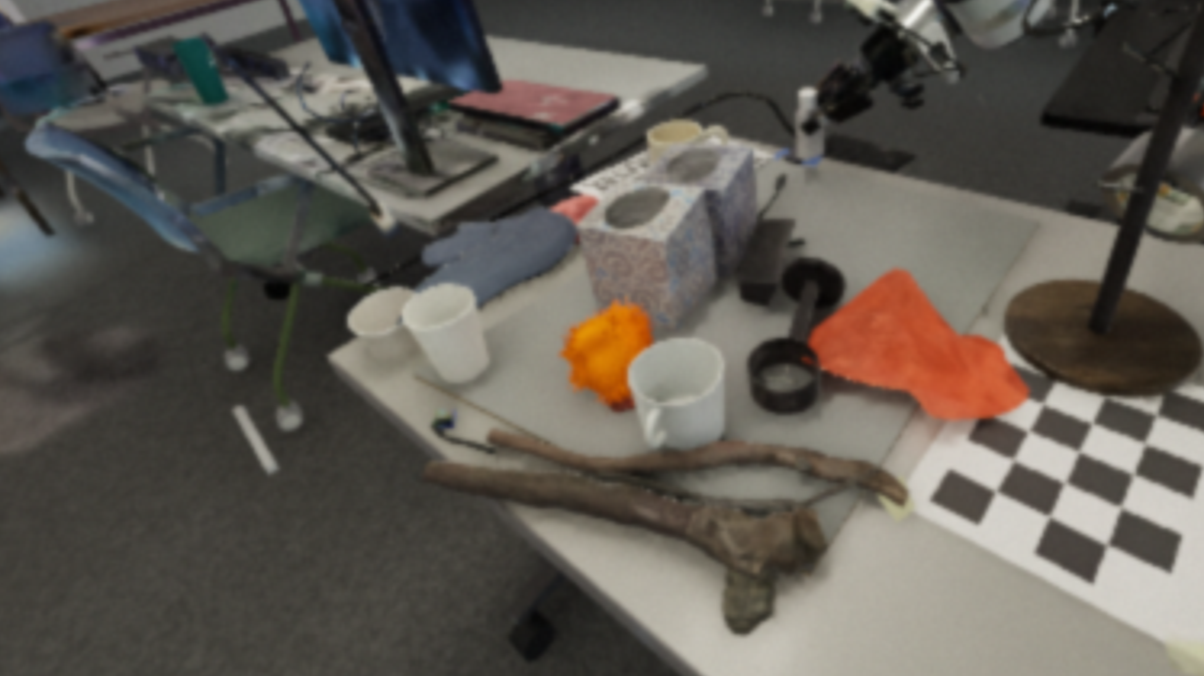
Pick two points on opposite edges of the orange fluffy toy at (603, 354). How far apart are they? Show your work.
Actual span: about 9.0 cm
Endpoints: (594, 389), (618, 303)
Apparent span = sqrt((618 - 594)^2 + (389 - 303)^2) = 89 px
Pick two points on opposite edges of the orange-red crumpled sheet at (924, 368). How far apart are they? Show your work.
Actual span: about 17.5 cm
Endpoints: (846, 306), (987, 418)
Apparent span = sqrt((987 - 846)^2 + (418 - 306)^2) = 180 px
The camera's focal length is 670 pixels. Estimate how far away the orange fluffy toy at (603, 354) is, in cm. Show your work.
Depth = focal length * actual span / apparent span = 670 * 9.0 / 89 = 67.8 cm
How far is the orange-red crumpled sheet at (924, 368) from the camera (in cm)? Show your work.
Depth = focal length * actual span / apparent span = 670 * 17.5 / 180 = 65.1 cm
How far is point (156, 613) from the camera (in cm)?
141.8
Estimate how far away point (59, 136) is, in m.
1.563
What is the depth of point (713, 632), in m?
0.504
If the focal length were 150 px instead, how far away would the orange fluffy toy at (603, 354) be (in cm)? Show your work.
Depth = focal length * actual span / apparent span = 150 * 9.0 / 89 = 15.2 cm
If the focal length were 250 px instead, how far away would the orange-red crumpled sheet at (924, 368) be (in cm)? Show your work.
Depth = focal length * actual span / apparent span = 250 * 17.5 / 180 = 24.3 cm
